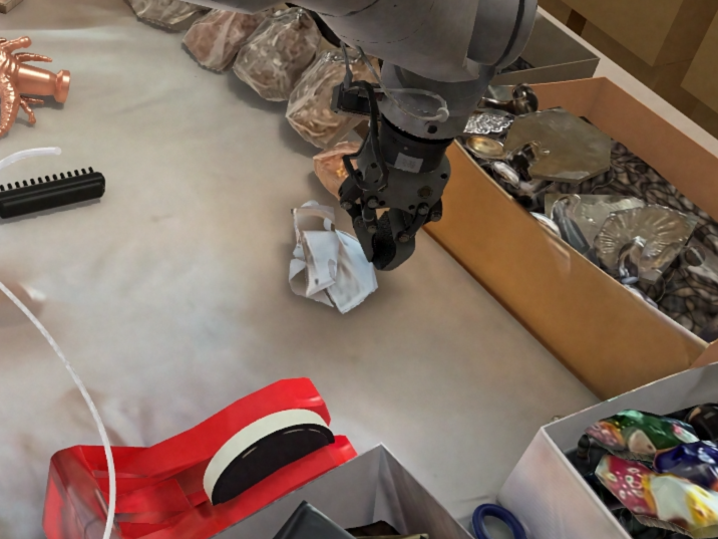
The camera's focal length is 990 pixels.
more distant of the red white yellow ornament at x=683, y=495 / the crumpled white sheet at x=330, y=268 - the crumpled white sheet
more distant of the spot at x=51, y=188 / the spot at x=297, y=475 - the spot at x=51, y=188
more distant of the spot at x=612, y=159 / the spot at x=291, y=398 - the spot at x=612, y=159
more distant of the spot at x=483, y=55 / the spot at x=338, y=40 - the spot at x=338, y=40
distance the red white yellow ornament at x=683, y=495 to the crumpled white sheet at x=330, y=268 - 35.1 centimetres
